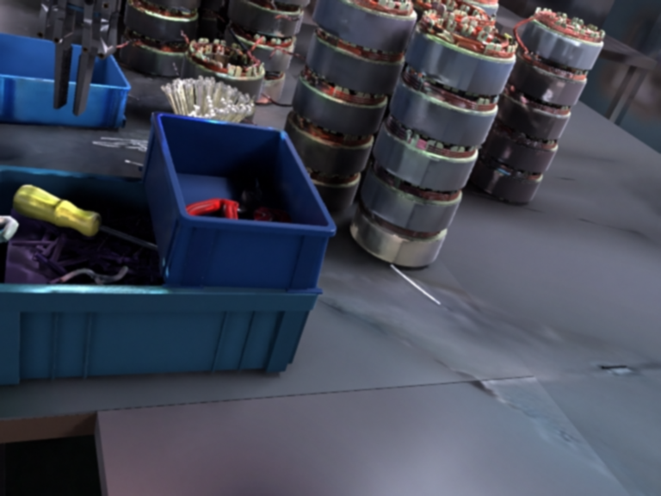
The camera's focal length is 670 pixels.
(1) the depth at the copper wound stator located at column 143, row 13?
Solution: The camera is separated from the copper wound stator located at column 143, row 13 by 110.1 cm.
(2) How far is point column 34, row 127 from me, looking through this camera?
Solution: Looking through the camera, point column 34, row 127 is about 89.0 cm away.
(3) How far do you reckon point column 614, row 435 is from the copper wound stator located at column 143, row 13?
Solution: The straight-line distance between point column 614, row 435 and the copper wound stator located at column 143, row 13 is 92.7 cm.
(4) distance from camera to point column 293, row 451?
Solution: From the lens, point column 293, row 451 is about 55.5 cm away.
